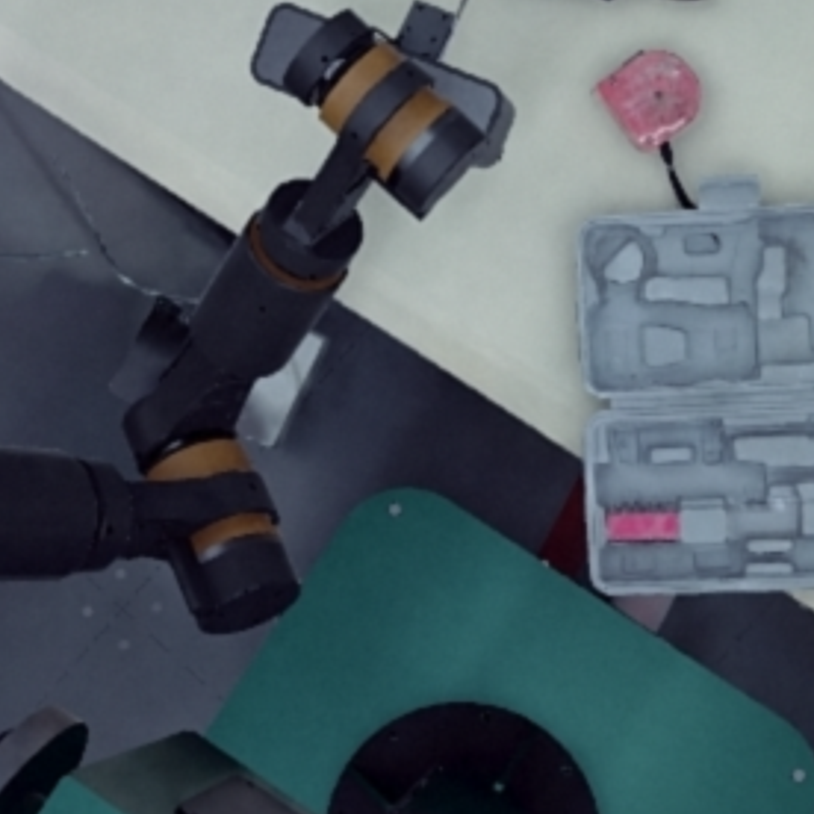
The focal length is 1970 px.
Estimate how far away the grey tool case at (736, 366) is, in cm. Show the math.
Physical size ≈ 26.7 cm
Endpoints: (728, 174), (746, 592)
Size in pixels = sqrt((746 - 728)^2 + (592 - 174)^2) = 418 px
Depth = focal length * physical size / size in pixels = 1970 * 26.7 / 418 = 125.8 cm
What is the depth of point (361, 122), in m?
0.95
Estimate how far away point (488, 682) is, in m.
1.78
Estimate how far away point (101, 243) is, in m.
2.10
